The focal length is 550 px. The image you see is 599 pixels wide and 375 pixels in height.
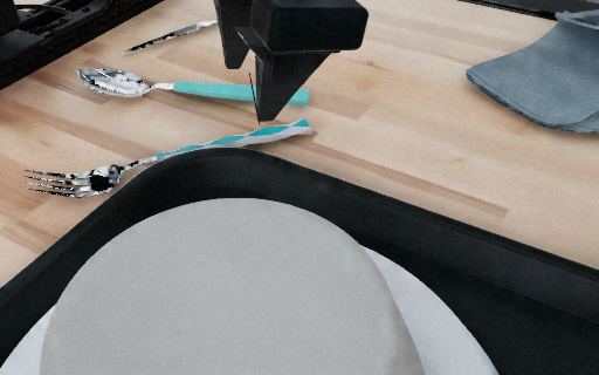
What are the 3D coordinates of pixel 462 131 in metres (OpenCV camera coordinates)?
(0.131, -0.045, 0.445)

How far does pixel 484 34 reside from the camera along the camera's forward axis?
57.1 centimetres

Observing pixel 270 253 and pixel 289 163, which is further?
pixel 289 163

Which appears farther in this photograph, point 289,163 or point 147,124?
point 147,124

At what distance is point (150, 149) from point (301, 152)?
0.117m

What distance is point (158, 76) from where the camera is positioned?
0.512 m

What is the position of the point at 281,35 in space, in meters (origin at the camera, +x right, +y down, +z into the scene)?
(-0.009, -0.076, 0.280)

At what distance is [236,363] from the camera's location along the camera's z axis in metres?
0.181

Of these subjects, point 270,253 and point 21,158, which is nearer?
point 270,253

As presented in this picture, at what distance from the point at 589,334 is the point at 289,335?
0.197 meters

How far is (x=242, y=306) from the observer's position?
198mm

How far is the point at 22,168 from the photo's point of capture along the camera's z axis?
41.4 centimetres

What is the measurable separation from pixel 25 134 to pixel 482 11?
1.573 ft

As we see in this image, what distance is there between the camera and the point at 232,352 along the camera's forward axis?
0.604 feet

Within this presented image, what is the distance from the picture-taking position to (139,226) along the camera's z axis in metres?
0.228

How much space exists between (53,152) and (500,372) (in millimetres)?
347

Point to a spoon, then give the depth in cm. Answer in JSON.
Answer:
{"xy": [119, 87], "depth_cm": 49.1}

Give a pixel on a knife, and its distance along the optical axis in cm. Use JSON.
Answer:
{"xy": [206, 25], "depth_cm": 58.0}

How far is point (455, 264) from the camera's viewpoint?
0.334 metres

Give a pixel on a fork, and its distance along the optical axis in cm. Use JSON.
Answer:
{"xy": [101, 182], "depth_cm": 39.7}
